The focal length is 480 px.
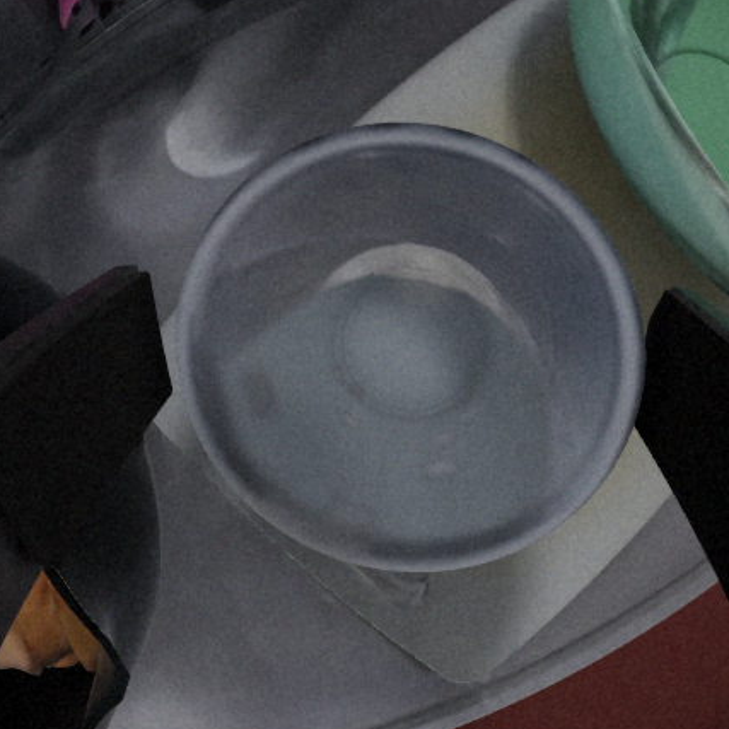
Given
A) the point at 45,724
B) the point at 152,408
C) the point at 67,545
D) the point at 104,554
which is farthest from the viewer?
the point at 45,724

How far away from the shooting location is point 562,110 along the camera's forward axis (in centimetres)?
15.6

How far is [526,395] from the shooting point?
0.108 meters

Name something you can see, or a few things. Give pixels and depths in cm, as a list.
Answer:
- translucent plastic cup (466,420): 13.3 cm

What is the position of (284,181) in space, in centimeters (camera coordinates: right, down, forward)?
(-1.3, -2.8, 7.1)

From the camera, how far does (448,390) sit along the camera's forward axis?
158 mm

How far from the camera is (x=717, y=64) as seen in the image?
0.138 meters

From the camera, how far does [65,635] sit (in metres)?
0.127

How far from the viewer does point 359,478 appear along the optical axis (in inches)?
3.79

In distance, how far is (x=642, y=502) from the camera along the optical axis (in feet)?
0.507

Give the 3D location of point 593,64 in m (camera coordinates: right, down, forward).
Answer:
(0.060, -0.083, 0.103)

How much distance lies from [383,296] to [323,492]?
0.289 ft

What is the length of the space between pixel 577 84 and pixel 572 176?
1.69 inches

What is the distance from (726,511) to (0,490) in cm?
8.3

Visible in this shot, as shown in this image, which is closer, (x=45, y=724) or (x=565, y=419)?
(x=565, y=419)

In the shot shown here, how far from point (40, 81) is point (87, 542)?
0.612 feet

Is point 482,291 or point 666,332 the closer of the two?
point 666,332

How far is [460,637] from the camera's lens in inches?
6.28
